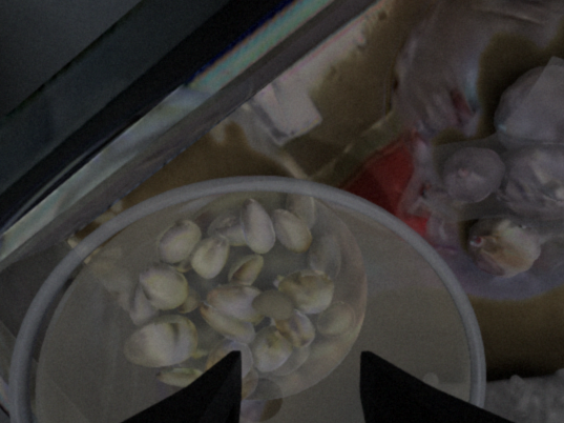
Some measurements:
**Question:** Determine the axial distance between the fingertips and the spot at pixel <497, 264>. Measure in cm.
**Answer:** Something like 11.9 cm.

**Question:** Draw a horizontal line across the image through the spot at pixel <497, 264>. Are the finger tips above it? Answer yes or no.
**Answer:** No.

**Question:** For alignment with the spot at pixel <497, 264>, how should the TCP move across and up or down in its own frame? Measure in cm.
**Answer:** In the gripper's own frame, pointing the fingers straight at the spot at pixel <497, 264> calls for a shift of 13.2 cm to the right and 1.3 cm down.

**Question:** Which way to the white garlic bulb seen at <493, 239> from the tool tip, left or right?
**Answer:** For the white garlic bulb seen at <493, 239>, it's right.

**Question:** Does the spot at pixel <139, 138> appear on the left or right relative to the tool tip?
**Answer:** The answer is left.

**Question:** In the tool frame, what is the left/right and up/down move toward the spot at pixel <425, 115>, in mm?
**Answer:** The sideways and vertical offset from the gripper's axis to the spot at pixel <425, 115> is 94 mm to the right and 82 mm up.

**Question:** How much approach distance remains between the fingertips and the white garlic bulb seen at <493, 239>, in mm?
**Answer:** 117 mm forward.

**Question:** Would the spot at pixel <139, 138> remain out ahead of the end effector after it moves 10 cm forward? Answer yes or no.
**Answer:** no

